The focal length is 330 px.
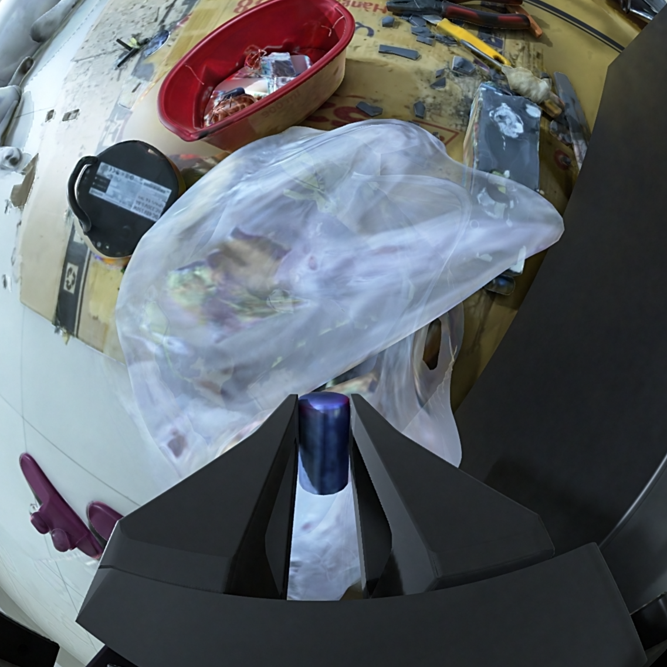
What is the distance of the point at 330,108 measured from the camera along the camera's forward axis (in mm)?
288

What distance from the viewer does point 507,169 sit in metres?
0.236

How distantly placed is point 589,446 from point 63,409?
62.7 cm

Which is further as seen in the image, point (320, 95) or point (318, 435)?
point (320, 95)

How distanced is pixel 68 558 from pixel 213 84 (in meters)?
0.986

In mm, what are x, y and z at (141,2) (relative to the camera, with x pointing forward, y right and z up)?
(296, -340, 601)

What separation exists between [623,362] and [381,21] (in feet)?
1.378

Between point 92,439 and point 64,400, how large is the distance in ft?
0.280

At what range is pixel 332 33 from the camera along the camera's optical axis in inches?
9.29

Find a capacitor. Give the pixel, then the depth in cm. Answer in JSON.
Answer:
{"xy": [330, 477], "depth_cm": 10.3}

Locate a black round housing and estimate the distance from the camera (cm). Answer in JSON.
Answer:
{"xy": [124, 203], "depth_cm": 26.7}

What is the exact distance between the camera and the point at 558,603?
0.077ft

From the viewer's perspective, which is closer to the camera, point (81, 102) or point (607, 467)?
point (607, 467)

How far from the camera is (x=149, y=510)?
0.125 ft

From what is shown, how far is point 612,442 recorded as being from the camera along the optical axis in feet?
0.313

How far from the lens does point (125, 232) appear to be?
277mm

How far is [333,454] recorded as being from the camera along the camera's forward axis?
0.337ft

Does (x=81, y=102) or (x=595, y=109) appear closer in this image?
(x=595, y=109)

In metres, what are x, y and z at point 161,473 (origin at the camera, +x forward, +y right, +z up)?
(0.376, -0.231, -0.192)
